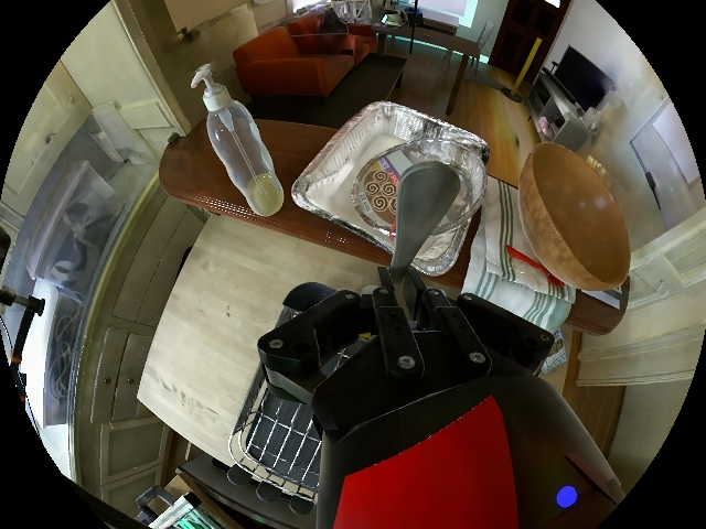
<question>Please estimate how far the wooden bowl located at column 594, row 247 lies from the clear pump bottle located at column 234, row 150. Round it.</question>
<answer>about 65cm</answer>
<question>Please estimate how far the kitchen drawer located at column 106, row 391 lies from pixel column 161, row 356. Round it.</question>
<answer>about 59cm</answer>
<question>Please estimate how far pixel column 306, row 186 lies from pixel column 113, row 219. Round it.</question>
<answer>about 86cm</answer>
<question>Please estimate how far pixel column 84, row 267 lies from pixel column 241, row 319. Round it.</question>
<answer>about 70cm</answer>
<question>Please estimate how far pixel column 430, row 162 lies from pixel column 213, row 152. Round it.</question>
<answer>about 57cm</answer>
<question>What is the depth value of the kitchen drawer located at column 106, row 391? Round it.</question>
<answer>about 54cm</answer>
